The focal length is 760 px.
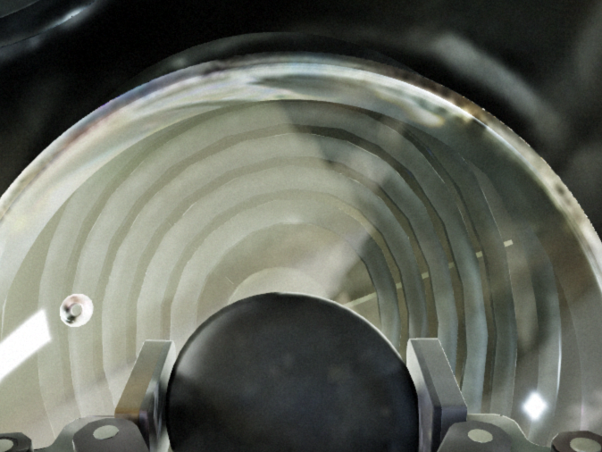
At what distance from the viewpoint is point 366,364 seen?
0.175 metres

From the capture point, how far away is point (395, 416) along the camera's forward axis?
0.174 meters

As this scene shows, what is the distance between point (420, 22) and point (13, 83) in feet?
0.488

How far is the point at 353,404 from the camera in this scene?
0.568 feet

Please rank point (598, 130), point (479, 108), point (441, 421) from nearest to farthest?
point (441, 421), point (479, 108), point (598, 130)

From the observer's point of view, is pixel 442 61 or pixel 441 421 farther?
pixel 442 61

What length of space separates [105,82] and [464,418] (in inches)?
7.15

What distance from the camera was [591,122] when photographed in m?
0.274

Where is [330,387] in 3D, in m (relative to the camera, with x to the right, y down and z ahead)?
(0.007, 0.037, 0.173)

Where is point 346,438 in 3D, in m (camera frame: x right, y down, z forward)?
(0.010, 0.048, 0.172)

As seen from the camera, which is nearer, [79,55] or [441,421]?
[441,421]

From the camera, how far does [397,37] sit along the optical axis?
27.8cm

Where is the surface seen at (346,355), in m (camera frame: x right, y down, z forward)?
(0.011, 0.030, 0.175)

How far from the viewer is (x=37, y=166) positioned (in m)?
0.229

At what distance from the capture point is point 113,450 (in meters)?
0.144

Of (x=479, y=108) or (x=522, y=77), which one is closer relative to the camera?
(x=479, y=108)

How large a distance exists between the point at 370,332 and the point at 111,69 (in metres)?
0.154

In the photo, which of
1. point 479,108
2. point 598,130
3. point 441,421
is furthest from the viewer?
point 598,130

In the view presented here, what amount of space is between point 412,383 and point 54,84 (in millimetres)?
174

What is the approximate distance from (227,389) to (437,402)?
4.7 centimetres

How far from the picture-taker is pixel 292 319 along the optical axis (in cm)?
17.6

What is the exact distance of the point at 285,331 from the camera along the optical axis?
6.88 inches
